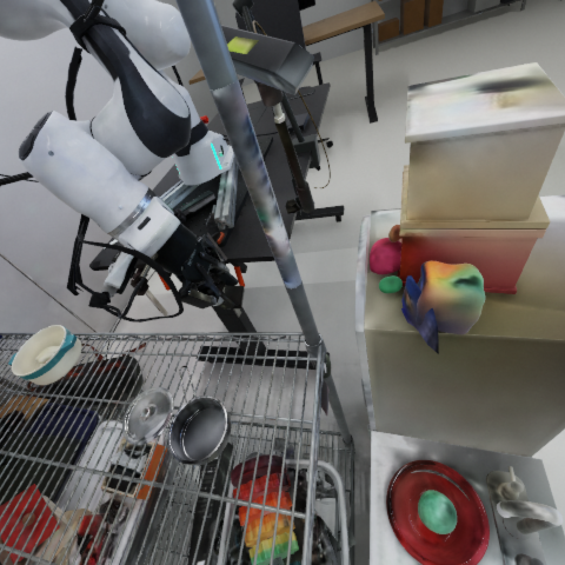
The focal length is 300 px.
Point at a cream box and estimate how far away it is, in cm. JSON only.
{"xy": [476, 135], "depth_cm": 25.7}
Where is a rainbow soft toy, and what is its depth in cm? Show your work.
Position in the image: (452, 303)
Edge pixels: (413, 325), (477, 268)
Apparent span = √((477 - 413)² + (325 - 268)²) = 86 px
True span ≈ 9.3 cm
Depth = focal length · true span / apparent span = 300 · 9.3 / 86 = 32.4 cm
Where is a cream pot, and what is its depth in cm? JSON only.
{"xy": [59, 365], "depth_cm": 63.9}
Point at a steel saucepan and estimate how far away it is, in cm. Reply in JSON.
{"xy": [200, 445], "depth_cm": 47.0}
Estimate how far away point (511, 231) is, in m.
0.305
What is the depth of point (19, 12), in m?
0.361
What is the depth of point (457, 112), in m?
0.275
